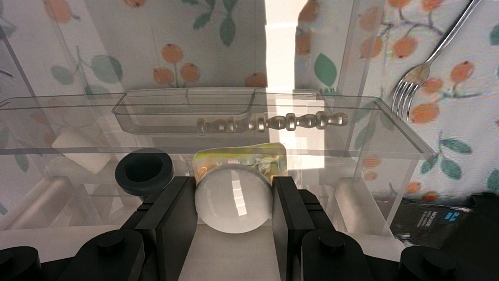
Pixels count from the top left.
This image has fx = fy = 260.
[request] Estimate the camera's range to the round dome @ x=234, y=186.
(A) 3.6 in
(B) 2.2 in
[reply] (A)
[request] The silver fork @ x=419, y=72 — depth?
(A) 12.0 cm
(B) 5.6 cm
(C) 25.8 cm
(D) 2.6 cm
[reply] (C)
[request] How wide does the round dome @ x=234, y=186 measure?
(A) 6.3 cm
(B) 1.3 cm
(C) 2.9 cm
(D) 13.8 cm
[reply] (C)
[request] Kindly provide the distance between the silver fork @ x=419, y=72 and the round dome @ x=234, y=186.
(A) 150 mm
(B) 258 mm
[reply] (B)
